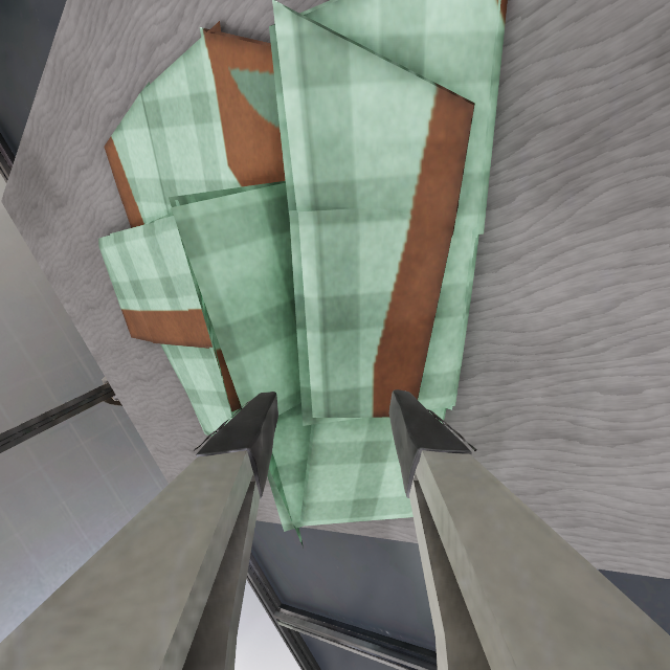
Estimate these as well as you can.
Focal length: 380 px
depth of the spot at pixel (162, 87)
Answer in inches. 7.8 inches
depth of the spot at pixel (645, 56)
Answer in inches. 4.1 inches
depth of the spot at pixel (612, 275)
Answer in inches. 5.0 inches
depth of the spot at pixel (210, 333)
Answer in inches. 5.8 inches
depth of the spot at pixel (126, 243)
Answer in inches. 10.3 inches
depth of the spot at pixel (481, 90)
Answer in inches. 4.8 inches
